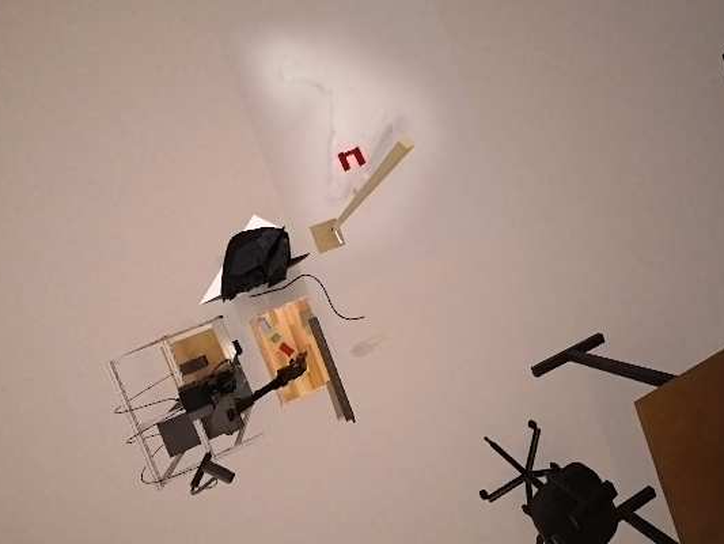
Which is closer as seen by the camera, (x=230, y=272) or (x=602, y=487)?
(x=230, y=272)

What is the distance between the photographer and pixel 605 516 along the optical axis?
1715 mm

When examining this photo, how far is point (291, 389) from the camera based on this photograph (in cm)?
126.1

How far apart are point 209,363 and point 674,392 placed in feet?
7.734

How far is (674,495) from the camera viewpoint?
150.3cm

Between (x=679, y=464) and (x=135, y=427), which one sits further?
(x=679, y=464)

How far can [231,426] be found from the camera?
0.805m

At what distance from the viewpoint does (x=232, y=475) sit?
831mm

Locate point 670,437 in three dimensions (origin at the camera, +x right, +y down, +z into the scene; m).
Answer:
(1.504, 0.811, 1.507)

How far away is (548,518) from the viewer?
1625mm

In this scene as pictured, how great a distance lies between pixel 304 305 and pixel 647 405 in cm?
171.4

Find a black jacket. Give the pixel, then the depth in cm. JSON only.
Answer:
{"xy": [245, 269], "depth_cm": 120.2}

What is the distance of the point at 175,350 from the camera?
1.478 metres

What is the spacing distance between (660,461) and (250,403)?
1960mm

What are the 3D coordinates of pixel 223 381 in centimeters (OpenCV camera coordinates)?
(-52.7, 41.2, 107.2)

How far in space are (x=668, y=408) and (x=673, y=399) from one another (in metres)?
0.052

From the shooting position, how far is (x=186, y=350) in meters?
1.490
